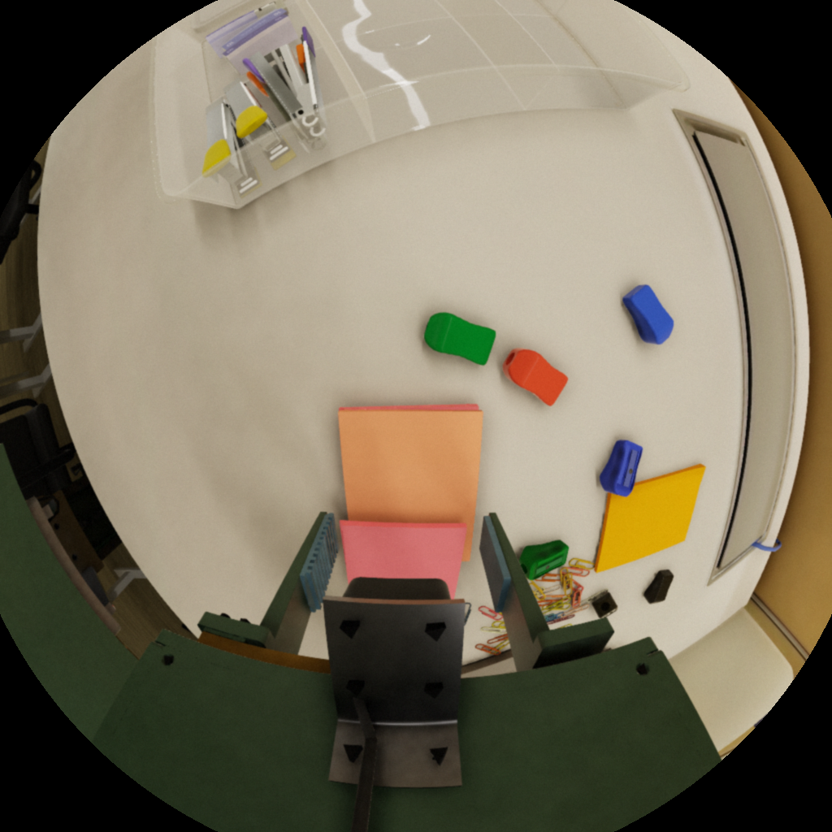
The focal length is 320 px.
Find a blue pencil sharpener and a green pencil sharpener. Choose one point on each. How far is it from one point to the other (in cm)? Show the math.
Blue pencil sharpener: at (622, 475), depth: about 16.9 cm
Green pencil sharpener: at (437, 331), depth: about 14.6 cm
Difference in the image plane: about 14.3 cm
Depth difference = 16.9 - 14.6 = 2.3 cm
Straight-line distance = sqrt(difference in the image plane^2 + depth difference^2) = sqrt(14.3^2 + 2.3^2) = 14.5 cm
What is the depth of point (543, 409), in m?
0.174
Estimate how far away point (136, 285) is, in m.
0.150
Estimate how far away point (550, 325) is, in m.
0.161
